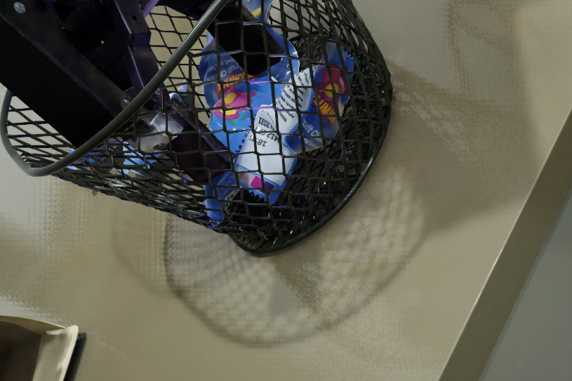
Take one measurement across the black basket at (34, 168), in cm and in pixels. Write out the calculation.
Physical size ≈ 12.7 cm
Edge pixels: (110, 195), (363, 21)
Apparent size = √((363 - 110)² + (195 - 21)²) = 307 px
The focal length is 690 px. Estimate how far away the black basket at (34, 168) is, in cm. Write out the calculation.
Distance = focal length · physical size / apparent size = 690 · 12.7 / 307 = 28.5 cm
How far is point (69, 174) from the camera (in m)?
0.26
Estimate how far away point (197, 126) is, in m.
0.24
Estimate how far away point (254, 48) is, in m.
0.34
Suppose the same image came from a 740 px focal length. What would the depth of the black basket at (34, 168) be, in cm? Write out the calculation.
Distance = focal length · physical size / apparent size = 740 · 12.7 / 307 = 30.6 cm
